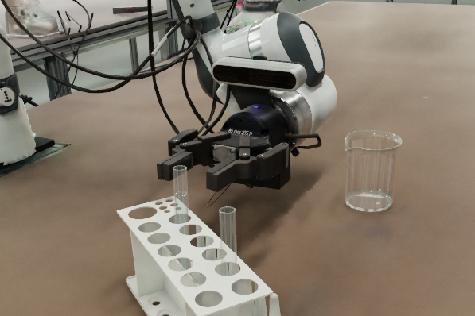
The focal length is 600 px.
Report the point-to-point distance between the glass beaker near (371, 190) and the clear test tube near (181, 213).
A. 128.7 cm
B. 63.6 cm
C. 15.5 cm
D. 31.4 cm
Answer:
D. 31.4 cm
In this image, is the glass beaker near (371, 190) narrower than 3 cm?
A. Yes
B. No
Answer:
B. No
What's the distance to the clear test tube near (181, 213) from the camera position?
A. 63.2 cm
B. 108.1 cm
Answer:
A. 63.2 cm
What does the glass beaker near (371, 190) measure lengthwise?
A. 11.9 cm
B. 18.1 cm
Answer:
A. 11.9 cm
